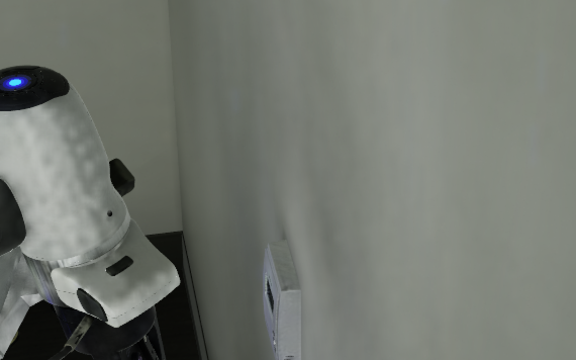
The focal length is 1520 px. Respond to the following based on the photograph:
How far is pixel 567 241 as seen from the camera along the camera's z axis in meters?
0.691

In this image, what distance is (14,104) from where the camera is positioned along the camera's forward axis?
1065 mm

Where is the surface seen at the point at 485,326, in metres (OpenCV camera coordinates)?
(0.109, 0.081, 0.849)

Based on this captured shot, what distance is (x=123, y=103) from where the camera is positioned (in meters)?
2.998

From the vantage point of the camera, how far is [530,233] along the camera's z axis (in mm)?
746

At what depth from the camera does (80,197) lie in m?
1.101

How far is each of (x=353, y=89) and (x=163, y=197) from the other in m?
2.037

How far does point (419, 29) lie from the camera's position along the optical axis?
36.11 inches

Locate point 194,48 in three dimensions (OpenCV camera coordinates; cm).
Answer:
(-15.0, -21.2, 243.0)

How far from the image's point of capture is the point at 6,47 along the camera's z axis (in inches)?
112.98

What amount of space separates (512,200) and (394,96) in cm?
25.3

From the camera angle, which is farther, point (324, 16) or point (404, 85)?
point (324, 16)

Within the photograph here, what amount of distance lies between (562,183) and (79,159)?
487 mm

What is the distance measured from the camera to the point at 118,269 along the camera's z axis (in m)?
1.119

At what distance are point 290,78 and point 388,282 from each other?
1.297 ft

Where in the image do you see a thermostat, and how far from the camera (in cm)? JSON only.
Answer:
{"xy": [276, 296], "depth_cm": 156.9}
